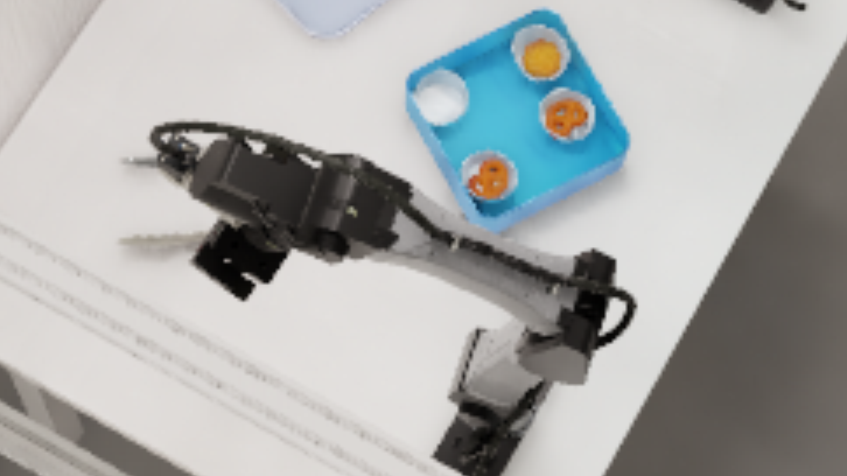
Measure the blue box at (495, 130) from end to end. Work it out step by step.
Actual size ≈ 19.4 cm
Edges: (434, 161), (598, 79)
Size in pixels = sqrt((598 - 434)^2 + (161 - 79)^2) = 183 px
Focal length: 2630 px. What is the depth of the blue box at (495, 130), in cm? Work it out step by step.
Depth = focal length * actual size / size in pixels = 2630 * 19.4 / 183 = 278.8 cm
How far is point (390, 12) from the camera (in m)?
2.816
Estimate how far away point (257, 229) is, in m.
2.284
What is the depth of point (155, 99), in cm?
275.3
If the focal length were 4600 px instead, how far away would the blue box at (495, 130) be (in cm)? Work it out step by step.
Depth = focal length * actual size / size in pixels = 4600 * 19.4 / 183 = 487.7 cm
